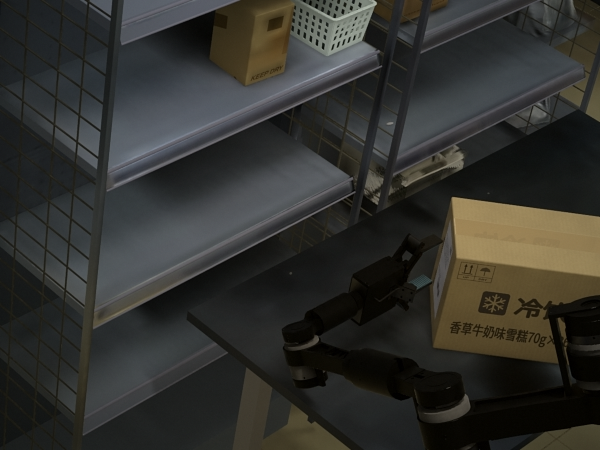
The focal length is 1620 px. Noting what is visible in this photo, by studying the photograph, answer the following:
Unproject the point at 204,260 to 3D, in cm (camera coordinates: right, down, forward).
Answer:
(-18.0, 6.8, 305.9)

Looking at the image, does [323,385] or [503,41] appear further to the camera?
[503,41]

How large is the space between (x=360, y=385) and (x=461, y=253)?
412 millimetres

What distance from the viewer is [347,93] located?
140.14 inches

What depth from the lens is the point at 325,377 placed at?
2.735 meters

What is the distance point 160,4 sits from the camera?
259.4 cm

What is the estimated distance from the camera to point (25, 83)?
113.11 inches

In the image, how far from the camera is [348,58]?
3098 millimetres

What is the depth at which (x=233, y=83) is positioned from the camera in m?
2.972

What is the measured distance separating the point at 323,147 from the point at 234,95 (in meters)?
0.747

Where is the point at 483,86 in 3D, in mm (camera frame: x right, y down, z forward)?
(414, -314, 3667)

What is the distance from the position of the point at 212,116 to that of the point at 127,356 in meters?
0.583

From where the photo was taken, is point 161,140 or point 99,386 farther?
point 99,386

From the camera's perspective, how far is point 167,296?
3358 millimetres

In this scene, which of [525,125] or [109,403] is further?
[525,125]

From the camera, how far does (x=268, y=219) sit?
10.387 ft

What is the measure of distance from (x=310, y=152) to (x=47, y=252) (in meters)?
0.650
